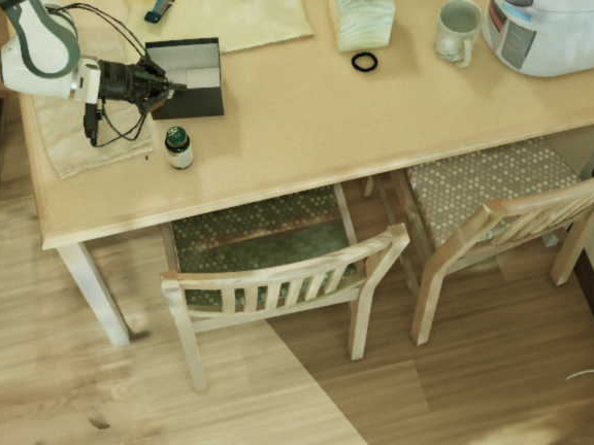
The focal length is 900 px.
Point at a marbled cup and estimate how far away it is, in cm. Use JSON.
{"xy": [460, 41], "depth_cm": 186.8}
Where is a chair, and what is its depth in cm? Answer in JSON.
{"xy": [319, 248], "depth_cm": 212.7}
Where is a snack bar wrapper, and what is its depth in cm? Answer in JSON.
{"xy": [159, 11], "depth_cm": 198.3}
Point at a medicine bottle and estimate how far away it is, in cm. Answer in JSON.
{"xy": [183, 157], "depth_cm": 180.8}
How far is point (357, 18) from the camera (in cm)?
186.0
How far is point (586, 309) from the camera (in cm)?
250.2
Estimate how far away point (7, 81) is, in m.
1.667
